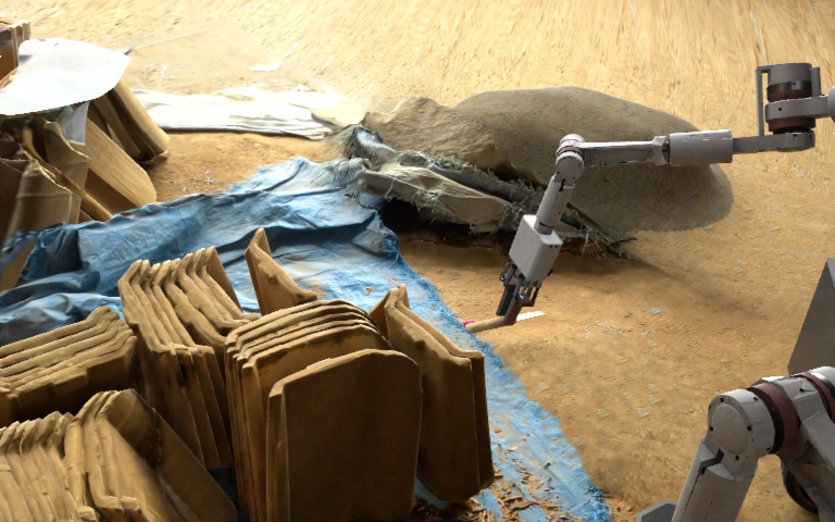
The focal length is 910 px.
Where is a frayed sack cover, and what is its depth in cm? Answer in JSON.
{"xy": [437, 194], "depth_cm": 190.7}
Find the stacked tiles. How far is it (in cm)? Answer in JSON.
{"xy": [91, 450], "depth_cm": 104.2}
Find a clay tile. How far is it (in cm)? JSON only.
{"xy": [351, 404], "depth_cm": 120.3}
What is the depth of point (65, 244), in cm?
162.3
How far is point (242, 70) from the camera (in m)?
2.695
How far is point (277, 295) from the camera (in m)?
1.326
